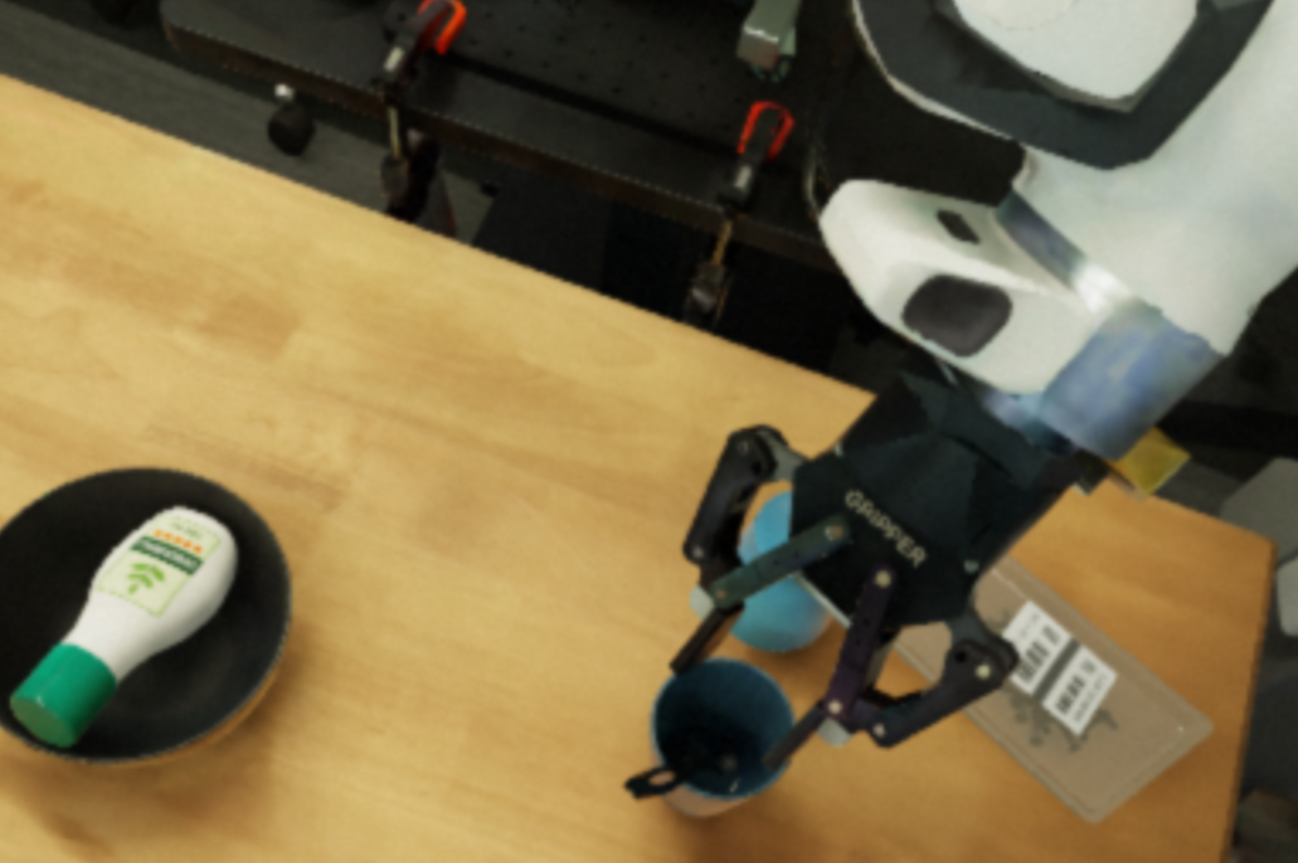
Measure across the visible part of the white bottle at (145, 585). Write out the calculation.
Physical span ≈ 6.1 cm
Edges: (112, 552), (191, 631)
Span in the image = sqrt((191 - 112)^2 + (631 - 552)^2) = 112 px
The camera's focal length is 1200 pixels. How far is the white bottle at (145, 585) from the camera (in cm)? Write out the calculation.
Depth = focal length * physical span / span in the image = 1200 * 6.1 / 112 = 65.4 cm
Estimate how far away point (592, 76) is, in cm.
79.3
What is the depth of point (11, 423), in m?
0.746
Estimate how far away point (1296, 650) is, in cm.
130.4
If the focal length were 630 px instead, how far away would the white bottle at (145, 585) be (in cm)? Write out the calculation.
Depth = focal length * physical span / span in the image = 630 * 6.1 / 112 = 34.3 cm
